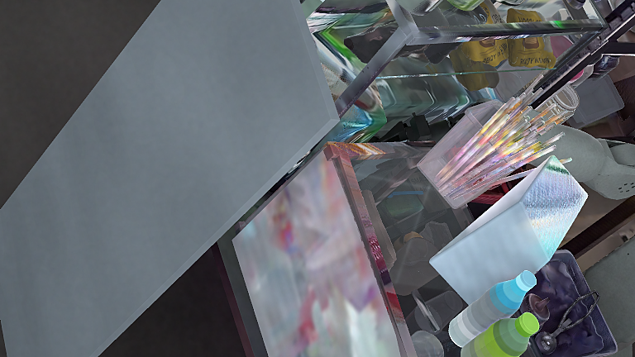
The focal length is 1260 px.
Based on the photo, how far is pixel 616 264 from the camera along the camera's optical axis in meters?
2.764

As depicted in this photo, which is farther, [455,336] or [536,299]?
[536,299]

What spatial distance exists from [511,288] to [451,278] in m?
0.168

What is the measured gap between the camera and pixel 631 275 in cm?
274.0

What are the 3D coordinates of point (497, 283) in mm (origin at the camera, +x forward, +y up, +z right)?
(2006, -166, 285)

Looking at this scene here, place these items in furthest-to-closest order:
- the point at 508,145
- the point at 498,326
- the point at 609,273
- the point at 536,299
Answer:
the point at 609,273, the point at 536,299, the point at 508,145, the point at 498,326

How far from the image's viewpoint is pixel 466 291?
2038mm

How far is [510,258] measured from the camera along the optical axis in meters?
1.978

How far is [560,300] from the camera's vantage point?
8.572 feet

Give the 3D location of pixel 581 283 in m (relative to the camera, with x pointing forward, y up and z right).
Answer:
(2.663, -0.220, 0.557)

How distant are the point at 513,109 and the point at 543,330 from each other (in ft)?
2.221

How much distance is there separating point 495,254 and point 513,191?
0.365ft

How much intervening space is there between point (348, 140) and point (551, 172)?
19.79 inches

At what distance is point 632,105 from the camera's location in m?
3.255

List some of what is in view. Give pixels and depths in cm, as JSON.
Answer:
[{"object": "iridescent box", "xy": [511, 233], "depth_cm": 197.3}, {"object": "metallic ice cream scoop", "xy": [543, 344], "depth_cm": 252.7}, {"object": "water bottle", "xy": [498, 307], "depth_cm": 190.2}]

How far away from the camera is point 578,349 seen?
257.4cm

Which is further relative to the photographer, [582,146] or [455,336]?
[582,146]

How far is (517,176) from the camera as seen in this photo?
208.4 centimetres
